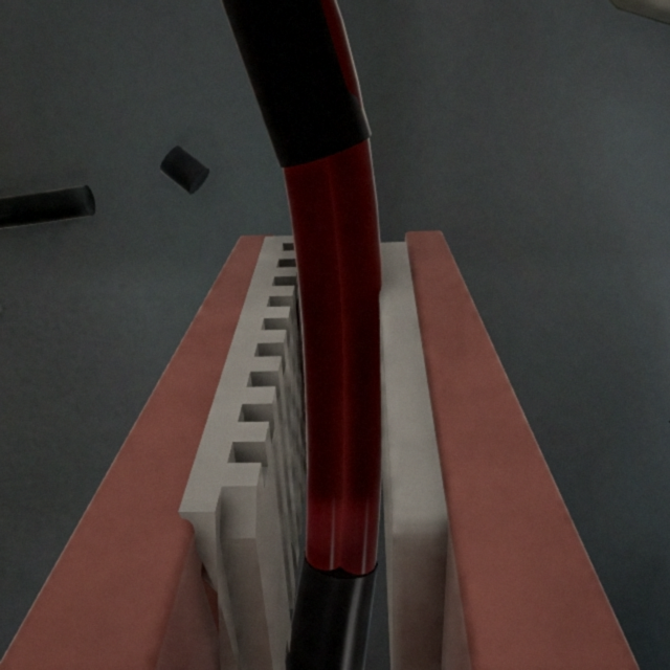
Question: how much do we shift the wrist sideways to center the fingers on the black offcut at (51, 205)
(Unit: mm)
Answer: Left 42 mm

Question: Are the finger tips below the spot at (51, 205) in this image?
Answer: Yes

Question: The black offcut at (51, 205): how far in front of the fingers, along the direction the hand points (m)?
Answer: Around 0.027 m

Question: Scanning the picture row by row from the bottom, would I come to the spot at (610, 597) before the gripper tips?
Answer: Yes

